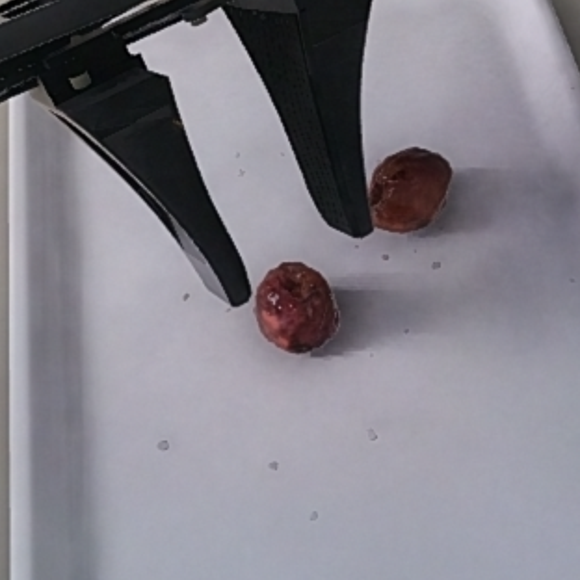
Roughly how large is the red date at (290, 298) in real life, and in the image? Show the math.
Actual span ≈ 2.6 cm
Endpoints: (277, 267), (312, 349)
Apparent span = √((312 - 277)² + (349 - 267)²) = 89 px
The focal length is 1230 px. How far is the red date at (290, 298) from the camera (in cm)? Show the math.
Depth = focal length · actual span / apparent span = 1230 · 2.6 / 89 = 35.9 cm
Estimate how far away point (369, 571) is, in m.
0.325
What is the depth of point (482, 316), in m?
0.370
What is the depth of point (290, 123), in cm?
34.3
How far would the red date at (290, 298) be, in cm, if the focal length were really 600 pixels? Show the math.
Depth = focal length · actual span / apparent span = 600 · 2.6 / 89 = 17.5 cm
